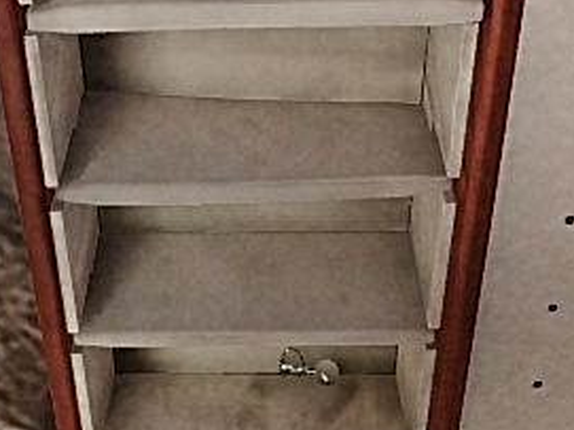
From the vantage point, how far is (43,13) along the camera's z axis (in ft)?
0.289

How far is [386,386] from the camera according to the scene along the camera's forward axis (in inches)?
5.51

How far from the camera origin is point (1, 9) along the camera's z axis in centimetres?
8.5

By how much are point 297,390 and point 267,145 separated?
51 millimetres

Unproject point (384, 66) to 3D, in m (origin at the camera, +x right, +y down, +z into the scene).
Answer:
(0.014, -0.022, 0.112)

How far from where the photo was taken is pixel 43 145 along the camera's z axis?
9.6 cm

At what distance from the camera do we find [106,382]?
0.133 m

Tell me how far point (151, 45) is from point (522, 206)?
0.185 ft

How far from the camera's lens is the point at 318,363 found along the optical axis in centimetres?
13.8

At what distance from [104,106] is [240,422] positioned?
5.8 centimetres

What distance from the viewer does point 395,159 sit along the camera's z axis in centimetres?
10.5

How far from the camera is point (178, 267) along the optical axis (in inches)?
4.75

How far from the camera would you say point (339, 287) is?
0.391ft

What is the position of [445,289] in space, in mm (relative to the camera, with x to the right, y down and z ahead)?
(23, 11, 115)

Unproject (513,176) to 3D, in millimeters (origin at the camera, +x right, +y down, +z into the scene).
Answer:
(29, -5, 101)
